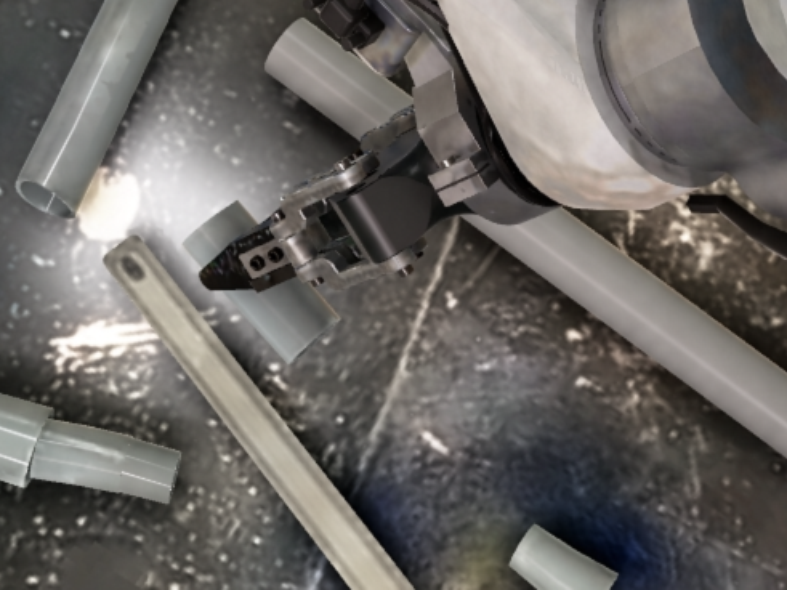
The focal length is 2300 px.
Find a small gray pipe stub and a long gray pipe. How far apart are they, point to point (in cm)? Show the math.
Small gray pipe stub: pixel (544, 552), depth ~ 87.0 cm
Long gray pipe: pixel (556, 258), depth ~ 90.4 cm
Offset in the image plane ~ 11.1 cm
Depth offset = 90.4 - 87.0 = 3.4 cm
Straight-line distance = sqrt(offset in the image plane**2 + depth offset**2) = sqrt(11.1**2 + 3.4**2) = 11.6 cm
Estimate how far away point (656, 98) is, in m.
0.657
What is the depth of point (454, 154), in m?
0.724
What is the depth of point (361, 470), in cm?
89.6
